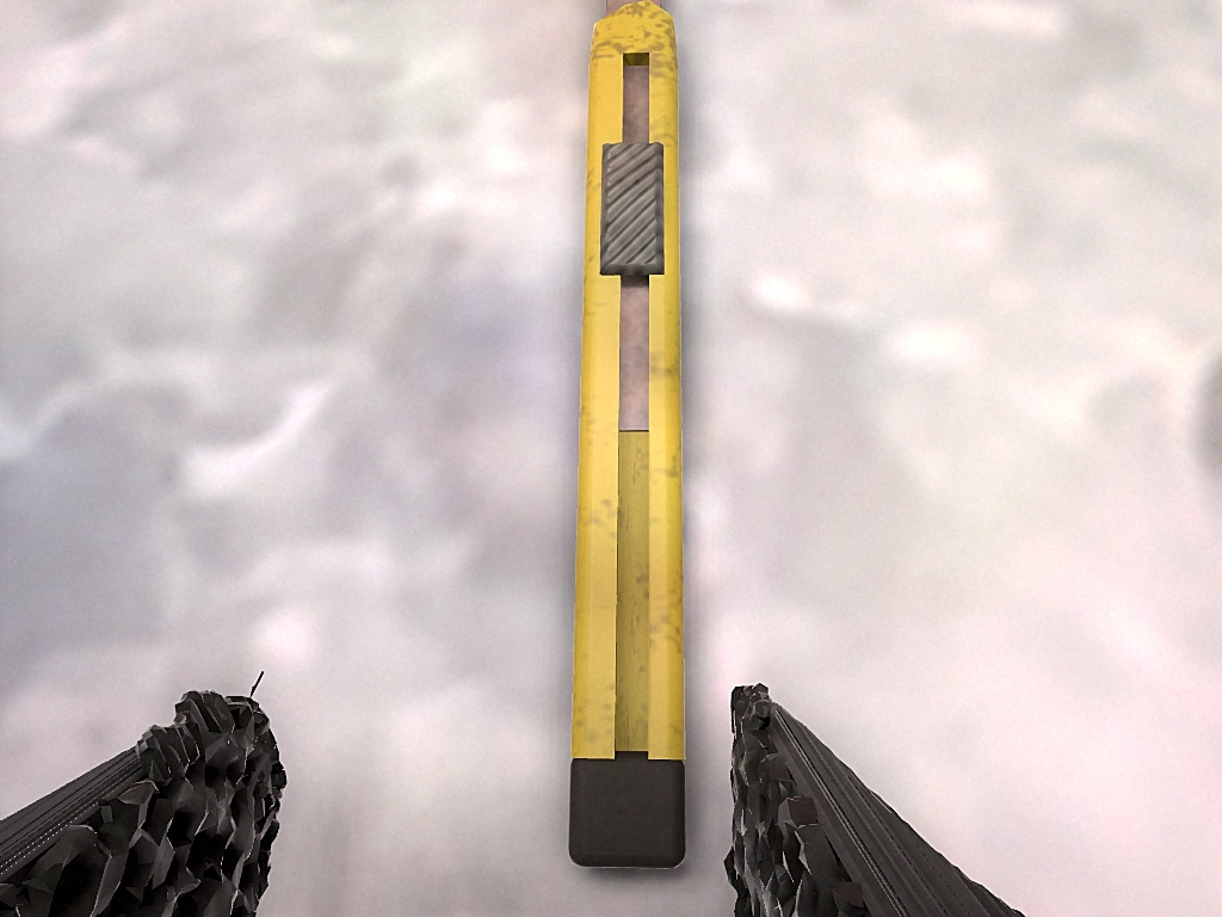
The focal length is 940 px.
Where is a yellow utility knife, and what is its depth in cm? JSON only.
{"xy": [643, 761], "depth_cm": 11.0}
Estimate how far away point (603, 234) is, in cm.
13.1
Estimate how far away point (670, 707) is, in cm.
11.2
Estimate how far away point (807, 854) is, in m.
0.061
